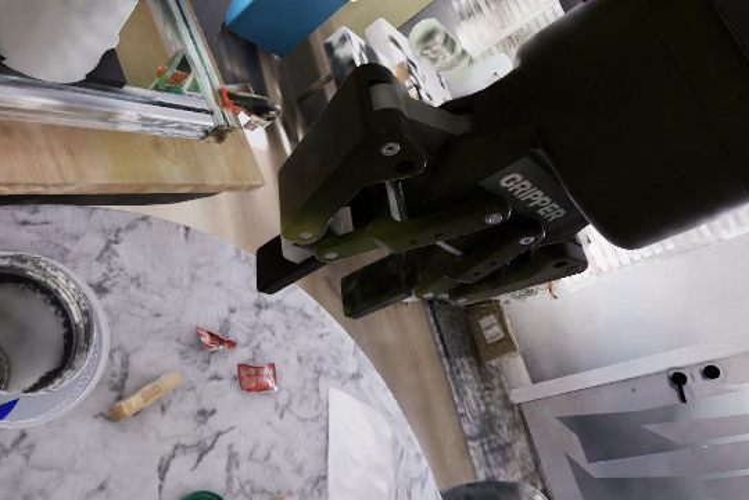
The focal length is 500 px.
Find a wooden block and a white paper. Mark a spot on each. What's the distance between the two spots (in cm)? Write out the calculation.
Wooden block: at (168, 379), depth: about 52.4 cm
White paper: at (358, 434), depth: about 75.3 cm
Offset across the image: about 26.2 cm
Depth offset = 75.3 - 52.4 = 22.9 cm
Straight-line distance = sqrt(offset across the image^2 + depth offset^2) = sqrt(26.2^2 + 22.9^2) = 34.8 cm
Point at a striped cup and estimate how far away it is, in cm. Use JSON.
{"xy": [32, 349], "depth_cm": 39.8}
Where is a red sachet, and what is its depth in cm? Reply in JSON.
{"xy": [247, 374], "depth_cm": 63.3}
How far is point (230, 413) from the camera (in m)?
0.598
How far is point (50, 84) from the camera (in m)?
0.489
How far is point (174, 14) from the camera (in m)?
0.681
